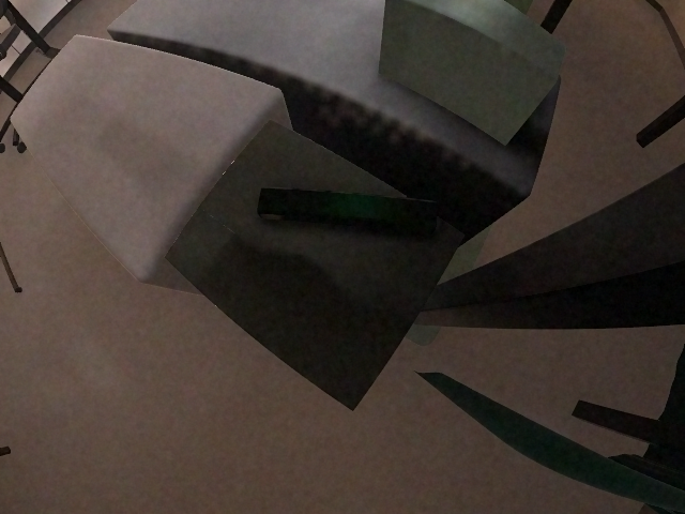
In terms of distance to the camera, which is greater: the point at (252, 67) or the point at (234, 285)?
the point at (252, 67)
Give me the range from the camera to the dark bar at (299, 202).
7.3 inches
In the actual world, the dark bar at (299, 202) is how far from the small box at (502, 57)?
6.4 inches
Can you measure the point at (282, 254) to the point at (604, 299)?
7.4 inches
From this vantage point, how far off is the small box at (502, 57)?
5.7 inches
